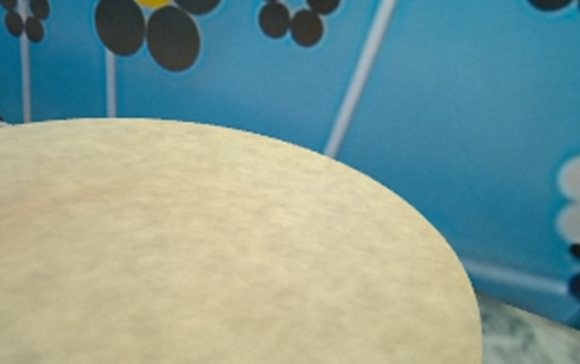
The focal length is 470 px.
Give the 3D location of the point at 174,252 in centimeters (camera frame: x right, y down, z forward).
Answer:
(-1.6, 1.0, 7.0)

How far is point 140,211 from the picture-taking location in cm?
7.9

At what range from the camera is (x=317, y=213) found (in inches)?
3.44

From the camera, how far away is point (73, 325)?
5.5cm

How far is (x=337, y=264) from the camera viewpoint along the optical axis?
0.241 ft

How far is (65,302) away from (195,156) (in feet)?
0.158

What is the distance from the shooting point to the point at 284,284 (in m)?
0.067

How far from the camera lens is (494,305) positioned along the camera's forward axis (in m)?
0.130

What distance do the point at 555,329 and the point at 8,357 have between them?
0.129 meters

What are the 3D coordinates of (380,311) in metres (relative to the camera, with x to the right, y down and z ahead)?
(0.013, 0.018, 0.065)

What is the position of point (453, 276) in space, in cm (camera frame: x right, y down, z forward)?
(2.8, 1.6, 7.5)

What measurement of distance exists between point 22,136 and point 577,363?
139 millimetres

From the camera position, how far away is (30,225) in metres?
0.071

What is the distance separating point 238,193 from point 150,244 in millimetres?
23

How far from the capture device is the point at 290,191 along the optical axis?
9.4cm

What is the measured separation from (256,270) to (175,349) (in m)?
0.018

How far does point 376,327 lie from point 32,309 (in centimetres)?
4.2

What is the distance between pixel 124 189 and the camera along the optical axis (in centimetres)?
8.4
